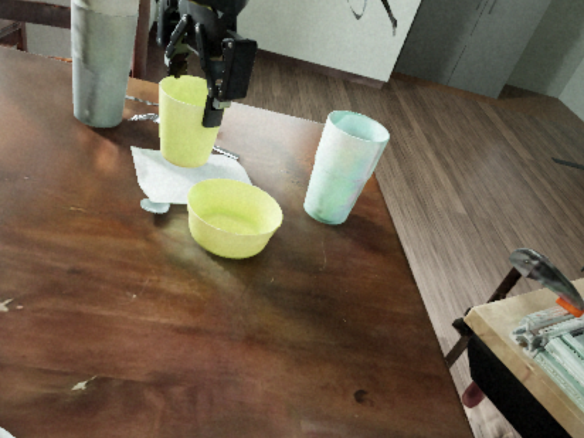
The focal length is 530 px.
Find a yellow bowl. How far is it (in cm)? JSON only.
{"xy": [228, 228], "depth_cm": 69.0}
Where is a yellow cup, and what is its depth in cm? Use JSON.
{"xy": [175, 118], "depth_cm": 57.2}
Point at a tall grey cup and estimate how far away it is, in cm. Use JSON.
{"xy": [105, 101], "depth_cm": 77.7}
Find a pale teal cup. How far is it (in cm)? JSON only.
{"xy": [353, 159], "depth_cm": 69.1}
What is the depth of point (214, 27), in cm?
51.3
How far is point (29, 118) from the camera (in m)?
0.78
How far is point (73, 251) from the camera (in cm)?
58.7
